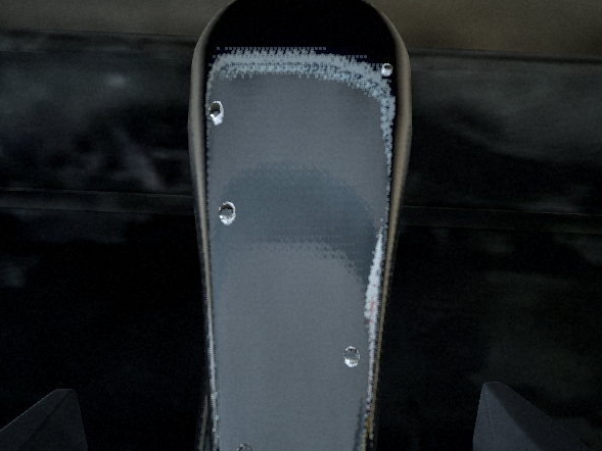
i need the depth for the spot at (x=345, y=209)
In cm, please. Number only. 13.0
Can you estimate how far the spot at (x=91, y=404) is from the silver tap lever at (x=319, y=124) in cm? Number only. 13.6
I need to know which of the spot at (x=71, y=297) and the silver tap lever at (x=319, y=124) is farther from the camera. spot at (x=71, y=297)
